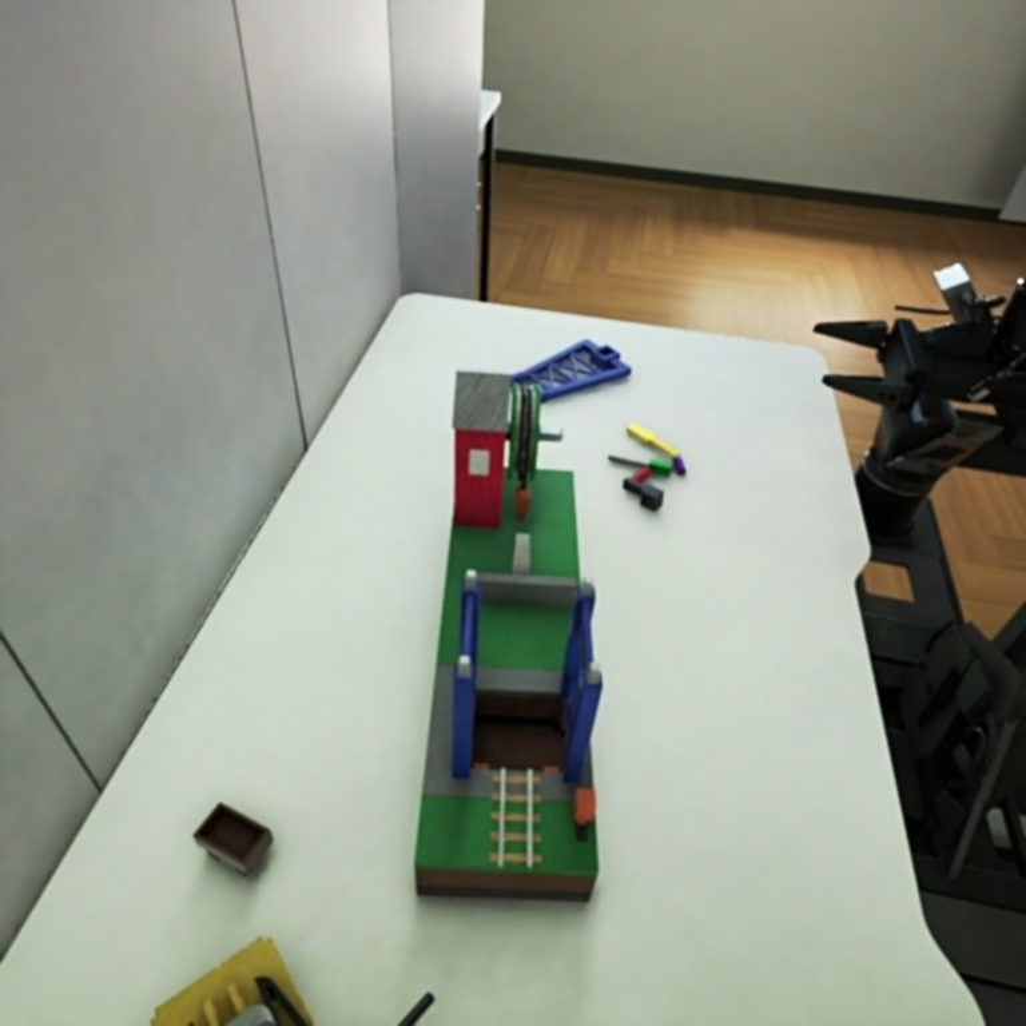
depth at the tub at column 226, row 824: 517 millimetres
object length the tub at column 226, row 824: 45 millimetres
